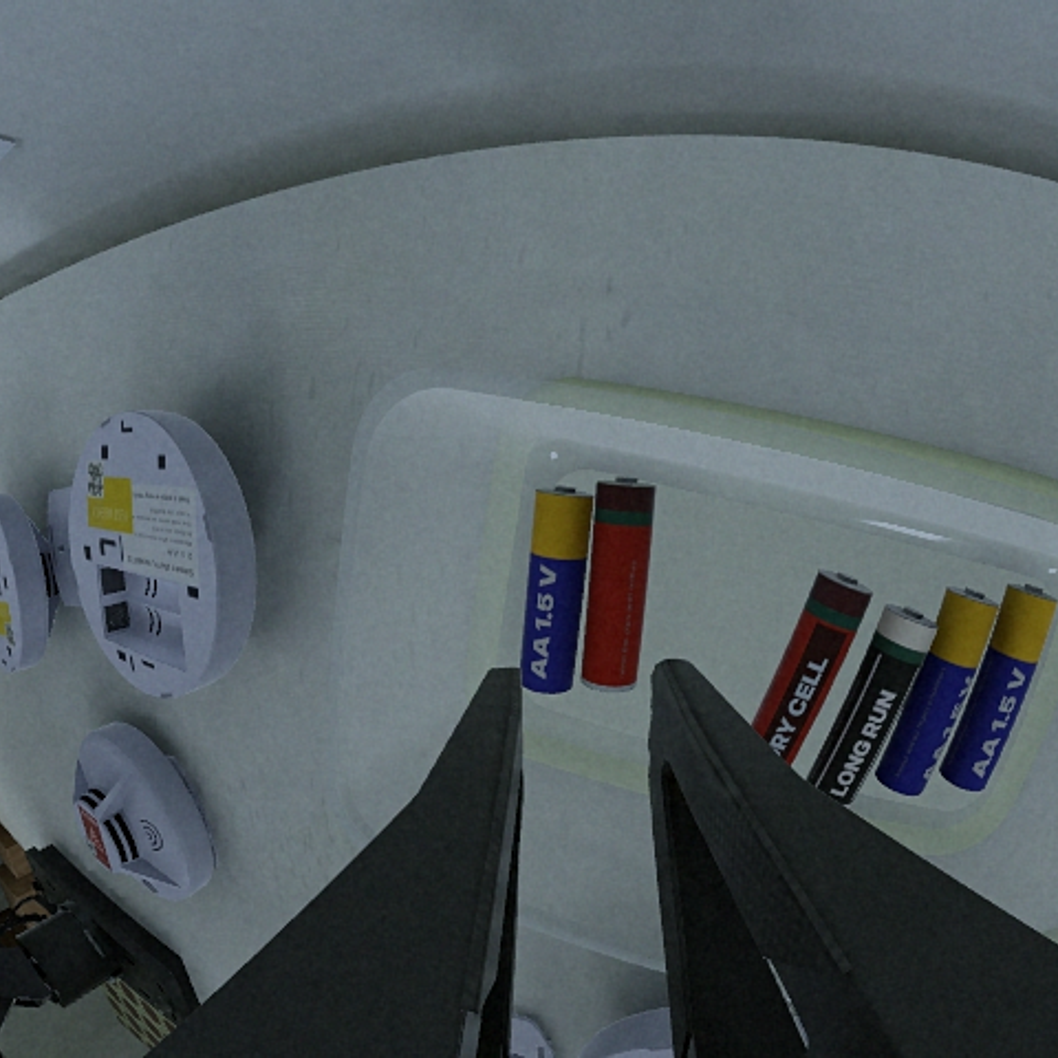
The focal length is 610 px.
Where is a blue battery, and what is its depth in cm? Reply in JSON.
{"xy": [554, 638], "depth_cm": 14.2}
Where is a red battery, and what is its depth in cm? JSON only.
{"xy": [620, 613], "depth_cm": 13.6}
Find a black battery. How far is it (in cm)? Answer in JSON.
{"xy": [898, 646], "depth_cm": 11.4}
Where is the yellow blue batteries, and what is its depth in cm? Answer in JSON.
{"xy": [915, 732], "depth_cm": 11.4}
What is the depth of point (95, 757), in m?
0.23
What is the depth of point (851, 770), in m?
0.12
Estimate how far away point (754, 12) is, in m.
0.11
